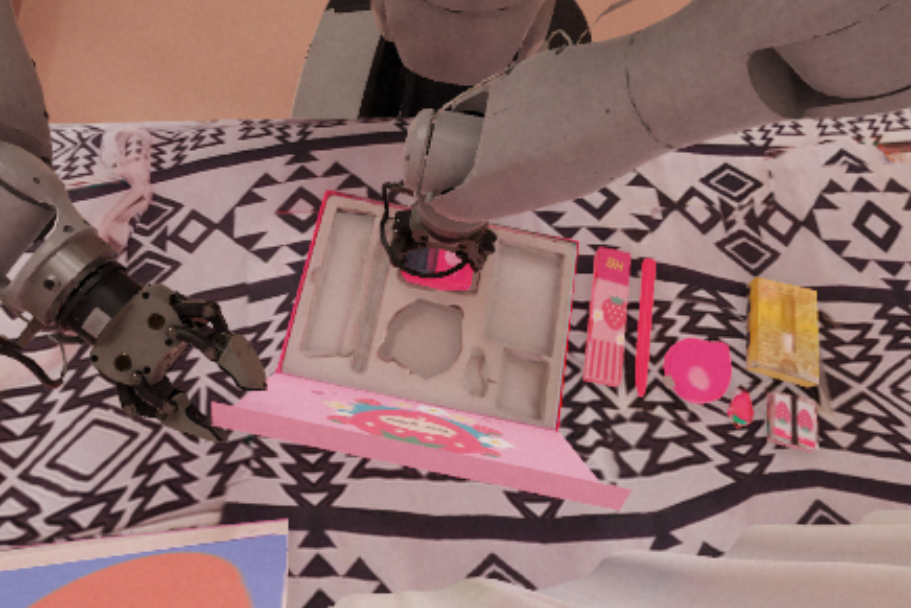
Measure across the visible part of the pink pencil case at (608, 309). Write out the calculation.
Real span ≈ 17.1 cm
Opposite edges: (601, 384), (614, 251)
Apparent span = √((614 - 601)² + (384 - 251)²) = 134 px
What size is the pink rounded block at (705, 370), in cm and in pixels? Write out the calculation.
Real span ≈ 7.9 cm
Opposite edges: (664, 370), (730, 370)
Apparent span = 730 - 664 = 66 px
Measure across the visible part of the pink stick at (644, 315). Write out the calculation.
Real span ≈ 17.5 cm
Opposite edges: (639, 396), (649, 259)
Apparent span = √((649 - 639)² + (396 - 259)²) = 137 px
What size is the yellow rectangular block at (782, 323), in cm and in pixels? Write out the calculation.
Real span ≈ 12.4 cm
Opposite edges: (782, 282), (782, 380)
Apparent span = 380 - 282 = 98 px
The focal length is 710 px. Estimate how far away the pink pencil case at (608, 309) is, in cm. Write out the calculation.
Depth = focal length × real span / apparent span = 710 × 17.1 / 134 = 90.6 cm
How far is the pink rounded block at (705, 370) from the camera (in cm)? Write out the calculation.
Depth = focal length × real span / apparent span = 710 × 7.9 / 66 = 85.0 cm
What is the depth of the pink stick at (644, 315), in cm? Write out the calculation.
Depth = focal length × real span / apparent span = 710 × 17.5 / 137 = 90.7 cm
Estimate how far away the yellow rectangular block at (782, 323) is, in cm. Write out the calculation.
Depth = focal length × real span / apparent span = 710 × 12.4 / 98 = 89.8 cm
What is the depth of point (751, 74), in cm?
38.6
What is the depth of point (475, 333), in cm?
81.3
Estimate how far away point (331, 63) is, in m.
1.437
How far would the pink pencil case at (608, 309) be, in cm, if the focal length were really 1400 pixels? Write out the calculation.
Depth = focal length × real span / apparent span = 1400 × 17.1 / 134 = 178.7 cm
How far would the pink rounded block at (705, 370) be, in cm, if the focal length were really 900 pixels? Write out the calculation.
Depth = focal length × real span / apparent span = 900 × 7.9 / 66 = 107.7 cm
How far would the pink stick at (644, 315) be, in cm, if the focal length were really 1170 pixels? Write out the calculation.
Depth = focal length × real span / apparent span = 1170 × 17.5 / 137 = 149.5 cm
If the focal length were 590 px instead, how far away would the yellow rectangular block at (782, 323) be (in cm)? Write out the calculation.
Depth = focal length × real span / apparent span = 590 × 12.4 / 98 = 74.7 cm
